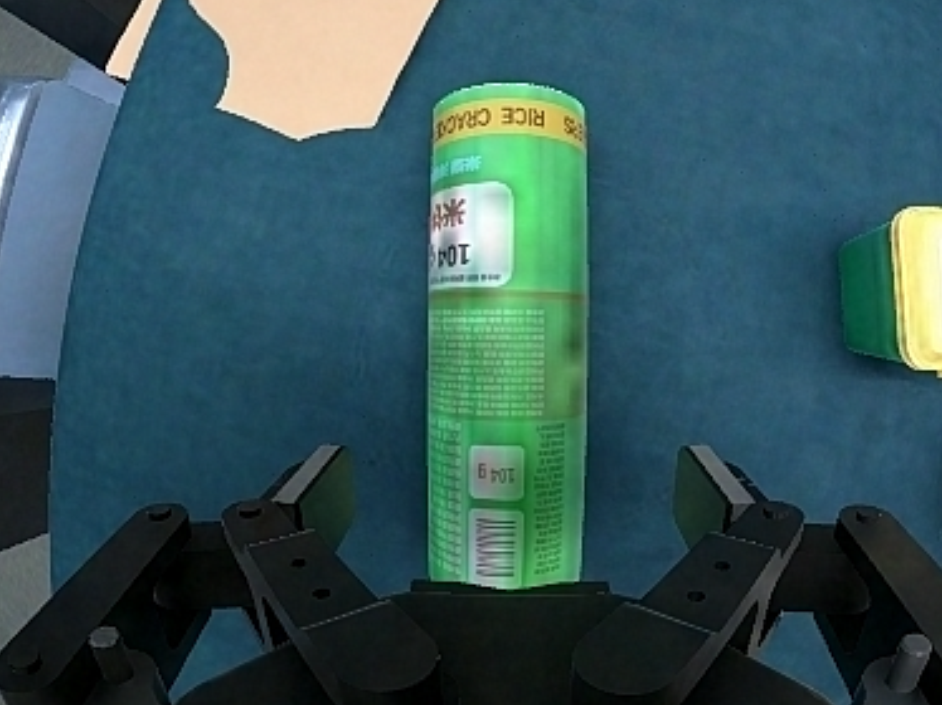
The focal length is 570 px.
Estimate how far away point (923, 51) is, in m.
0.262
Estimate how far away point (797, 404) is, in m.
0.259
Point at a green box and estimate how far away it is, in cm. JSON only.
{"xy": [862, 275], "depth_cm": 23.4}
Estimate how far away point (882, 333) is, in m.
0.216
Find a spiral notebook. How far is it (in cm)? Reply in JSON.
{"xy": [295, 13], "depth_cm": 27.5}
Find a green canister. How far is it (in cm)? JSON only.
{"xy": [505, 409], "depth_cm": 20.1}
